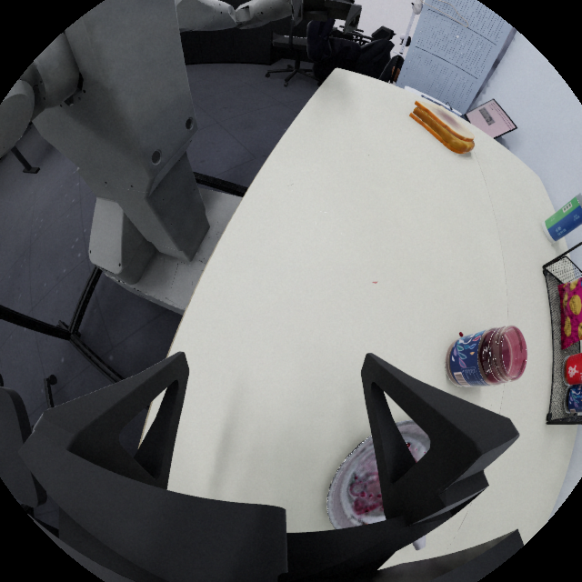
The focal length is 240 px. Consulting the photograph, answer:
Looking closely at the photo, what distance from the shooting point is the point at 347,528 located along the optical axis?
0.164ft

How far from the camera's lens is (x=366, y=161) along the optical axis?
1.021 ft

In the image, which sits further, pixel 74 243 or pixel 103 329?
pixel 74 243

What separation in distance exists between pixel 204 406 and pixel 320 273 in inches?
6.85

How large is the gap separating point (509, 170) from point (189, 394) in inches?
33.16

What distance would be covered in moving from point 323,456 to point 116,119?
527mm

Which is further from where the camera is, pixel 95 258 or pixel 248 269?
pixel 95 258

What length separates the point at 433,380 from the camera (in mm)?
211

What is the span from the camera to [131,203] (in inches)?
19.02

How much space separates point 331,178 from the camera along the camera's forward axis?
11.44 inches

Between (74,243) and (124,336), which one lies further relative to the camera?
(74,243)

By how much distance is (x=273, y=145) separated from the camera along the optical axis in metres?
1.380

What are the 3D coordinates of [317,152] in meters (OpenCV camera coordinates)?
(0.040, -0.204, 0.309)

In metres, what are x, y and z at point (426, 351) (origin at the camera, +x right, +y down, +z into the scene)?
(0.146, 0.065, 0.222)

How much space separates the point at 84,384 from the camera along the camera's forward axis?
0.806 metres

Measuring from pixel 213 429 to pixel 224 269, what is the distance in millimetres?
157

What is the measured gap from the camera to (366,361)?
0.108 meters
